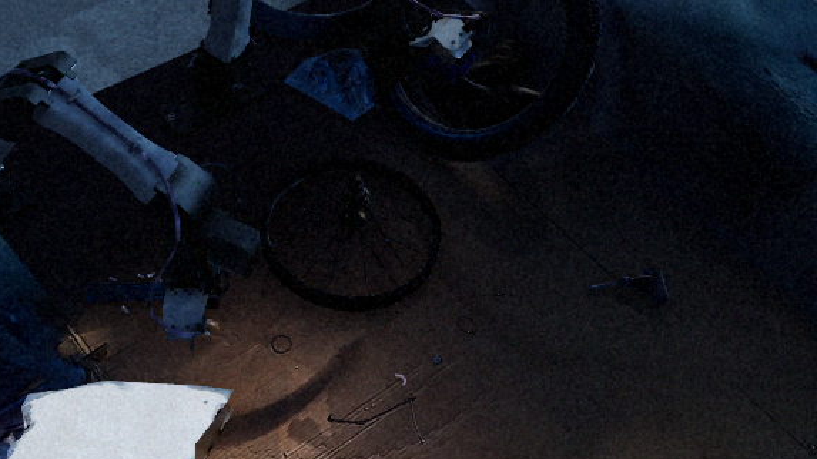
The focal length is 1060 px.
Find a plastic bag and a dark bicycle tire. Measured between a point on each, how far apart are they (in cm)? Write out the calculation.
Plastic bag: pixel (330, 86), depth ≈ 190.3 cm
Dark bicycle tire: pixel (395, 101), depth ≈ 186.5 cm
Offset across the image ≈ 12.1 cm
Depth offset = 190.3 − 186.5 = 3.8 cm
Total distance = √(offset across the image² + depth offset²) = √(12.1² + 3.8²) = 12.7 cm
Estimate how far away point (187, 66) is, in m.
1.91
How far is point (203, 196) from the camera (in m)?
1.38
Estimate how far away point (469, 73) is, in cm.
196.6
